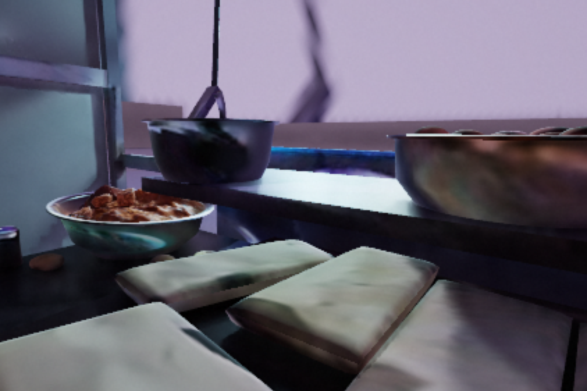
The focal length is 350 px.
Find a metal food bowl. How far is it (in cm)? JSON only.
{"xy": [131, 242], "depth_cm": 70.7}
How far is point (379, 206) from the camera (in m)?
0.382
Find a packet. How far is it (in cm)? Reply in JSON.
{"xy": [362, 306], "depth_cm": 21.0}
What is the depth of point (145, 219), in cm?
72.1
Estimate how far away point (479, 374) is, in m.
0.162
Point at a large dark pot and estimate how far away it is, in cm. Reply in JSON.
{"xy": [239, 148], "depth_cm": 53.5}
